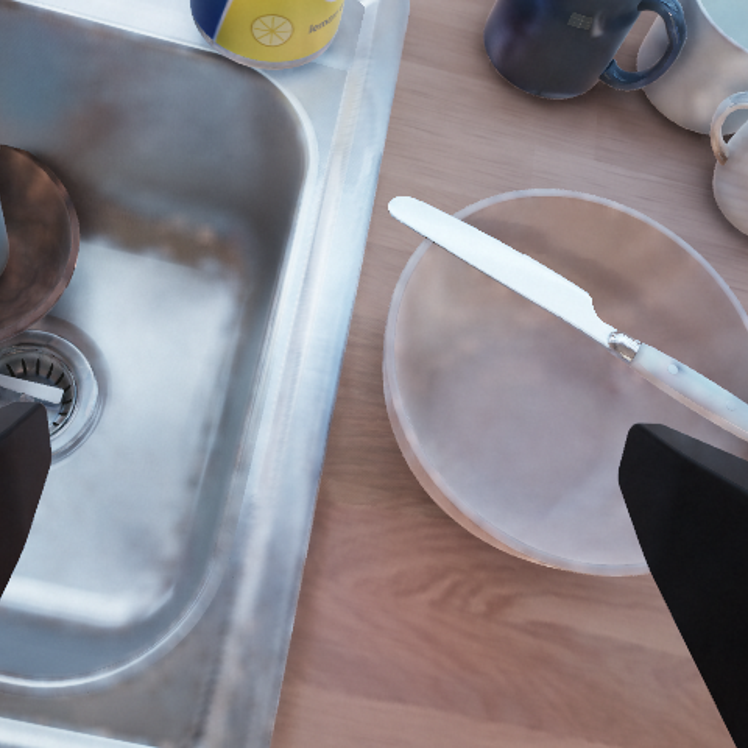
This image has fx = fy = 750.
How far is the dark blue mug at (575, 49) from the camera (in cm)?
47.6
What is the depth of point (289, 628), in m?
0.364
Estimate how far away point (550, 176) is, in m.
0.498
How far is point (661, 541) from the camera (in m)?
0.101
